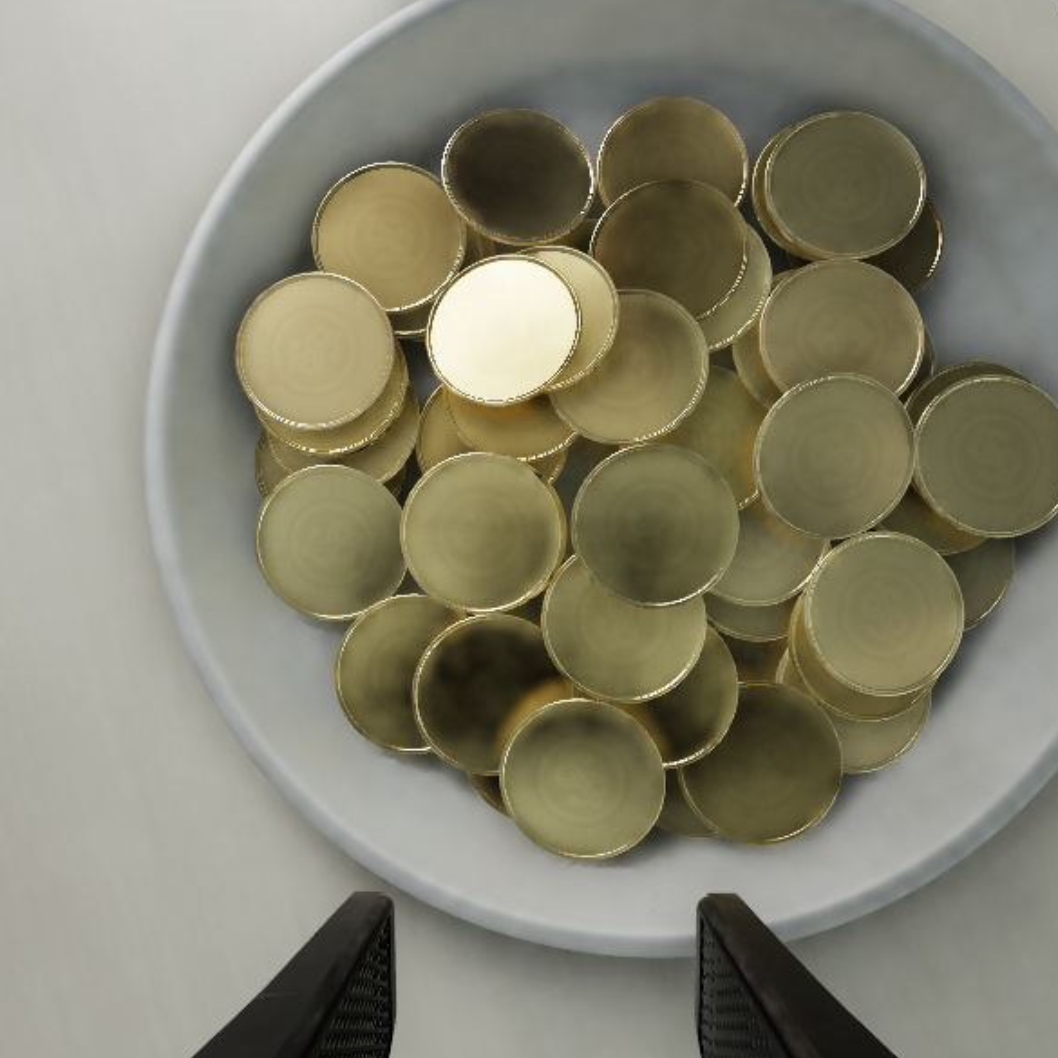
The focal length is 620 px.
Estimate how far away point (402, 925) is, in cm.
13.7
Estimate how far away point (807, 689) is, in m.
0.128
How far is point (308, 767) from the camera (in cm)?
12.3
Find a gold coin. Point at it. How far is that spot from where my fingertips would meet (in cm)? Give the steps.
Where the fingertips would meet: pixel (545, 951), depth ≈ 9.1 cm
Gold coin: pixel (751, 623), depth ≈ 13.0 cm
Ahead = object depth - fingertip depth = 13.0 - 9.1 = 3.9 cm
Right of the fingertips ≈ 4.3 cm
Down from the fingertips ≈ -4.3 cm
Straight-line distance = sqrt(ahead^2 + right^2 + down^2) = sqrt(3.9^2 + 4.3^2 + (-4.3)^2) = 7.2 cm
